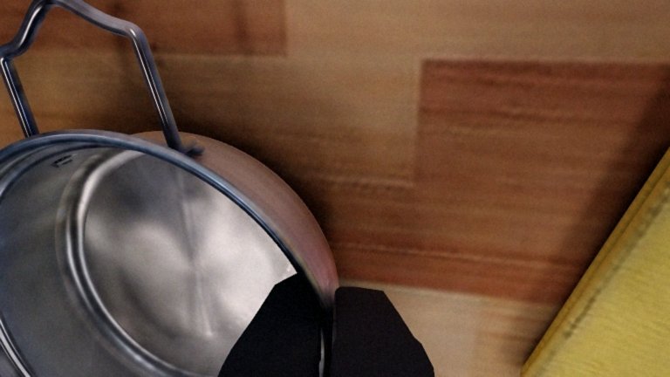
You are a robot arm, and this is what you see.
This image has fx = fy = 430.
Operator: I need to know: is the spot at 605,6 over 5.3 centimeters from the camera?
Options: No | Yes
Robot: Yes
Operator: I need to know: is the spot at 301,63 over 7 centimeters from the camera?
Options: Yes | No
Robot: Yes
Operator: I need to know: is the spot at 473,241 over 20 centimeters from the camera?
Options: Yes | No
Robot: No
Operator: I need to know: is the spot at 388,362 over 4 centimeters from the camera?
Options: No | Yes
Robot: Yes
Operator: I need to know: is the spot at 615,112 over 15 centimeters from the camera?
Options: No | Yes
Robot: No
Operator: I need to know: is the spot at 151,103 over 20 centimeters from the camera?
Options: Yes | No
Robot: No
